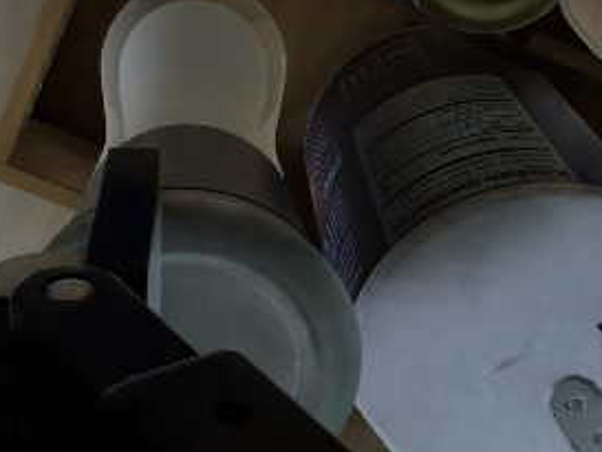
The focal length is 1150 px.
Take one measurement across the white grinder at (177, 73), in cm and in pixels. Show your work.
True size ≈ 5.5 cm
Endpoints: (101, 70), (284, 79)
Apparent size = √((284 − 101)² + (79 − 70)²) = 183 px
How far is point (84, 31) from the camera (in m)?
0.378
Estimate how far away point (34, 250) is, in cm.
41.9
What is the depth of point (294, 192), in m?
0.396
